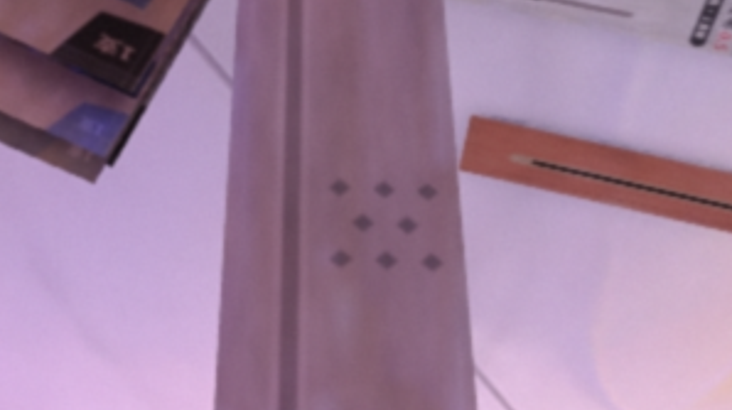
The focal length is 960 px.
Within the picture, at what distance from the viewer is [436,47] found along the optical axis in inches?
5.71

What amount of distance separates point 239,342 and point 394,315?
20mm

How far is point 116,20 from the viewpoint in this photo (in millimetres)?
179

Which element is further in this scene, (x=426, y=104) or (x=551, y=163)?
(x=551, y=163)

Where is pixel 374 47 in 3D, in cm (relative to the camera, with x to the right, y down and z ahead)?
(0.1, -2.3, 14.3)

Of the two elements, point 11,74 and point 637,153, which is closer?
point 11,74

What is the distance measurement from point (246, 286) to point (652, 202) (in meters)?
0.32

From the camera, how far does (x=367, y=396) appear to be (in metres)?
0.11

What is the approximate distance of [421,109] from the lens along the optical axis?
0.14m

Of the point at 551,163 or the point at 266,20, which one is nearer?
the point at 266,20

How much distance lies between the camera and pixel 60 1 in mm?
176

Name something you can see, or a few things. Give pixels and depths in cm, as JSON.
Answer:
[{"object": "orange-brown pen packet", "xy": [657, 197], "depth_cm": 40.8}]

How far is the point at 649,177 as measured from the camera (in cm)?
40.1

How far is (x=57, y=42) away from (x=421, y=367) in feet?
0.31

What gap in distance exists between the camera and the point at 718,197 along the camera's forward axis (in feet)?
1.31

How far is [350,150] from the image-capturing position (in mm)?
133

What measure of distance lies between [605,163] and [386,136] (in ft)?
0.93

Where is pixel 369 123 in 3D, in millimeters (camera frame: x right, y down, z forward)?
(1, -11, 135)
